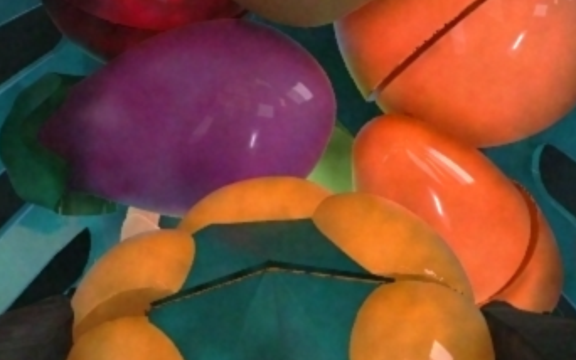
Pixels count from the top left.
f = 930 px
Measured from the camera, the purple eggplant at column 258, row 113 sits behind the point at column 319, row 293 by 0.071 m.
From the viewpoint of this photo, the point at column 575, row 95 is 0.195 m away.
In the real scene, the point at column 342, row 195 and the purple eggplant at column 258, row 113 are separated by 0.060 m, point to point.
